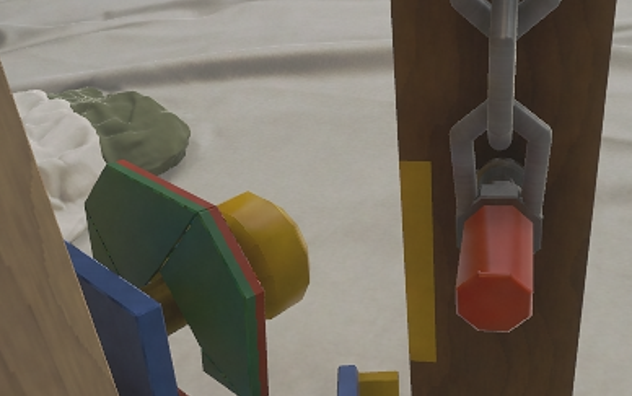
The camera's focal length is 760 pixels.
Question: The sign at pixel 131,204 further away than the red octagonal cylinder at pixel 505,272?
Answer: Yes.

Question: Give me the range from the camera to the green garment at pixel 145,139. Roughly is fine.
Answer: 55 cm.

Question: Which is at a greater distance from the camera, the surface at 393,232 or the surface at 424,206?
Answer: The surface at 393,232.

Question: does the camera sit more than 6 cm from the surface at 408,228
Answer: Yes.

